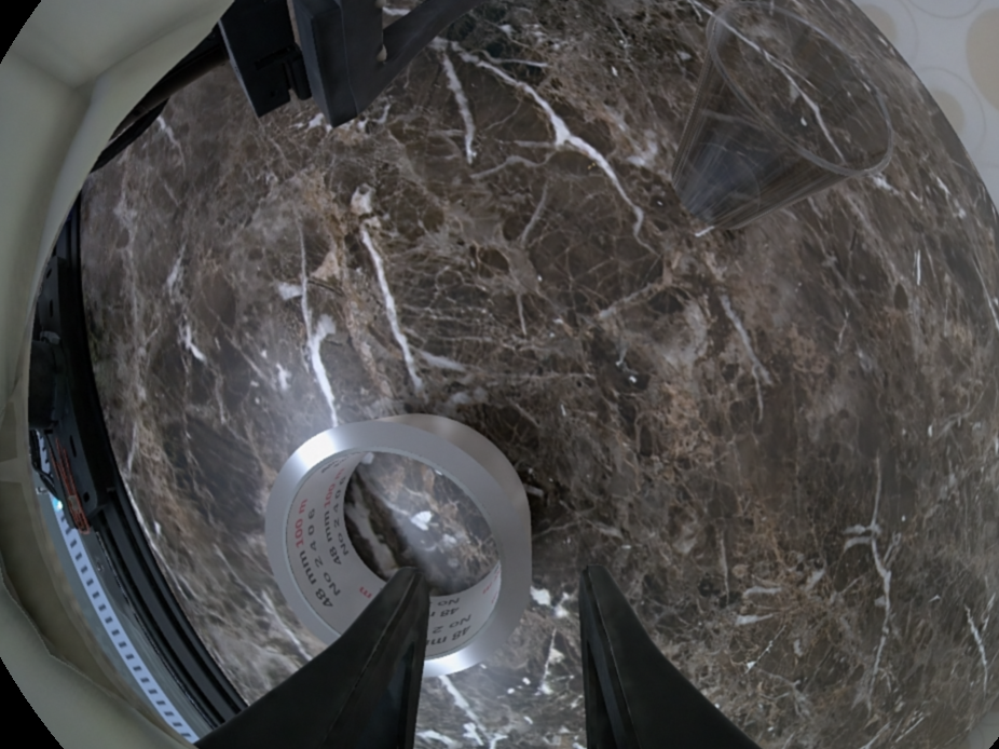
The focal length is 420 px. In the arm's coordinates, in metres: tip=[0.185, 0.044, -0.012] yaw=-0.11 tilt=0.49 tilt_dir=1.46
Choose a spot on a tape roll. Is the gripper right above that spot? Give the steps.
Tape roll: pixel (312, 567)
Going straight down, the gripper lands at: (505, 550)
Gap right in the image ≈ -0.075 m
Gap up in the image ≈ -0.018 m
Image right, in the arm's axes = (cos(yaw), sin(yaw)) = (cos(-0.11), sin(-0.11)) = (0.994, -0.110)
Image up, in the arm's axes = (-sin(yaw), cos(yaw)) = (0.110, 0.994)
Move = gap right · image right + gap up · image up = -0.075 · (0.994, -0.110) + (-0.018) · (0.110, 0.994) = (-0.077, -0.010) m
Target = tip + move = (0.185, 0.044) + (-0.077, -0.010) = (0.108, 0.034) m
Distance to move = √((-0.077)² + (-0.010)²) = 0.078 m
Lined up (within 0.02 m)? 0.078 ≥ 0.02, so no
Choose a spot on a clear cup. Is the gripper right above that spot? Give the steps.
Clear cup: pixel (770, 146)
Going straight down, the gripper lands at: (505, 550)
Gap right in the image ≈ 0.081 m
Gap up in the image ≈ 0.122 m
Image right, in the arm's axes = (cos(yaw), sin(yaw)) = (cos(-0.11), sin(-0.11)) = (0.994, -0.110)
Image up, in the arm's axes = (-sin(yaw), cos(yaw)) = (0.110, 0.994)
Move = gap right · image right + gap up · image up = 0.081 · (0.994, -0.110) + 0.122 · (0.110, 0.994) = (0.094, 0.112) m
Target = tip + move = (0.185, 0.044) + (0.094, 0.112) = (0.279, 0.156) m
Distance to move = √(0.094² + 0.112²) = 0.146 m
Lined up (within 0.02 m)? 0.146 ≥ 0.02, so no
